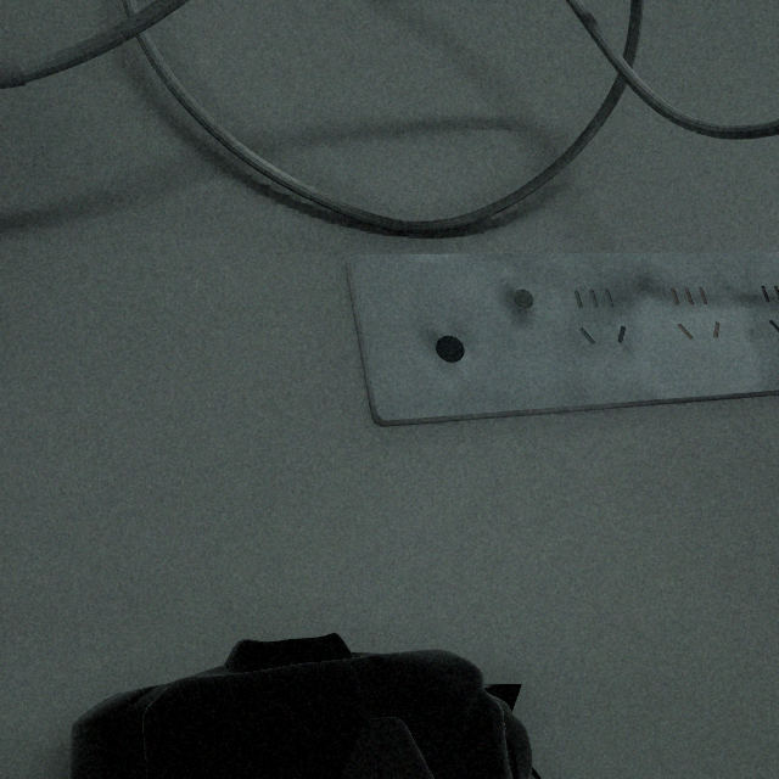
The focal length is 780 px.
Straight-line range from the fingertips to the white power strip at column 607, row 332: 7.8 inches.
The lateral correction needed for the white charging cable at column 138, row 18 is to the left.
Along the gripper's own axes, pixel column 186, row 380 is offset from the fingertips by 2.2 inches to the left, 0.3 inches up and 5.3 inches forward.
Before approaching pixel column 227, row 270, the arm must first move 1.9 inches to the left and 1.4 inches up.
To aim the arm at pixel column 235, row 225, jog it 1.8 inches to the left and 1.9 inches up.
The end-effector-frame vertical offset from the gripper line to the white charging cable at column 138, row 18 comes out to 4.0 inches up.
